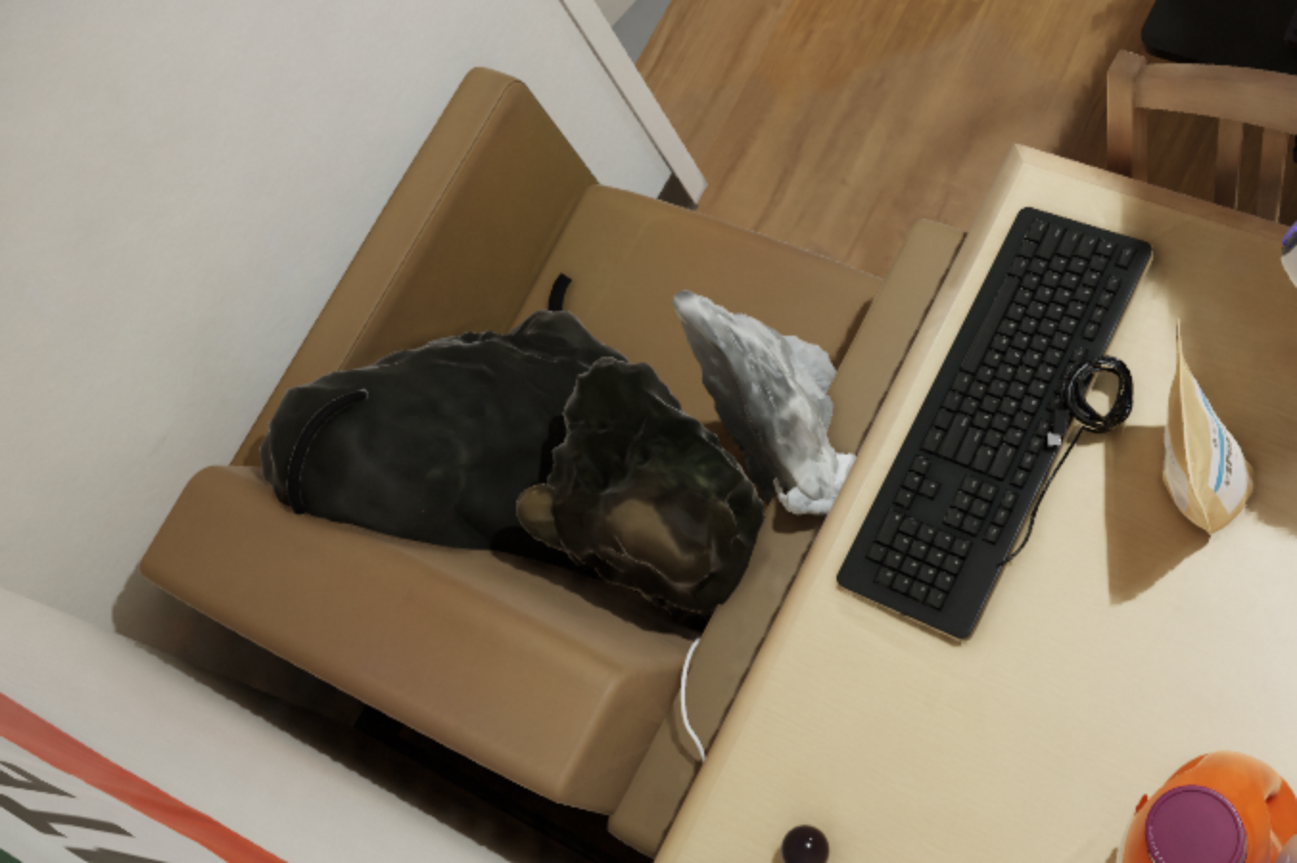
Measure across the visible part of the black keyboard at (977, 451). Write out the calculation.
Real size ~ 44.7 cm
Opposite edges: (901, 613), (1086, 224)
Apparent size = sqrt((1086 - 901)**2 + (613 - 224)**2) = 431 px
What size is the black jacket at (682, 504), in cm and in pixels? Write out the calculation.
Real size ~ 23.9 cm
Opposite edges: (564, 437), (753, 545)
Apparent size = sqrt((753 - 564)**2 + (545 - 437)**2) = 218 px
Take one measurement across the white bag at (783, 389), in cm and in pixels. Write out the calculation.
Real size ~ 14.1 cm
Opposite edges: (721, 420), (832, 365)
Apparent size = sqrt((832 - 721)**2 + (420 - 365)**2) = 124 px
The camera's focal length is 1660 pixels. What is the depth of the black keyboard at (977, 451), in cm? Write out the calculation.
Depth = focal length * real size / apparent size = 1660 * 44.7 / 431 = 172.2 cm
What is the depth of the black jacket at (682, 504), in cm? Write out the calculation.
Depth = focal length * real size / apparent size = 1660 * 23.9 / 218 = 182.0 cm
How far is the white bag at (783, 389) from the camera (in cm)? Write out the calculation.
Depth = focal length * real size / apparent size = 1660 * 14.1 / 124 = 188.8 cm
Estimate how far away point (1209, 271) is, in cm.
168.0
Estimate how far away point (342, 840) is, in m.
1.245
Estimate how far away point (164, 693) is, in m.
1.609
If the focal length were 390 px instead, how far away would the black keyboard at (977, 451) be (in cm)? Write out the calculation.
Depth = focal length * real size / apparent size = 390 * 44.7 / 431 = 40.4 cm
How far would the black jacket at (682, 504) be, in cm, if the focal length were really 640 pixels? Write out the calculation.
Depth = focal length * real size / apparent size = 640 * 23.9 / 218 = 70.2 cm
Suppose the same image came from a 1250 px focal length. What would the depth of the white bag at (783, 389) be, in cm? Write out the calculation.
Depth = focal length * real size / apparent size = 1250 * 14.1 / 124 = 142.1 cm
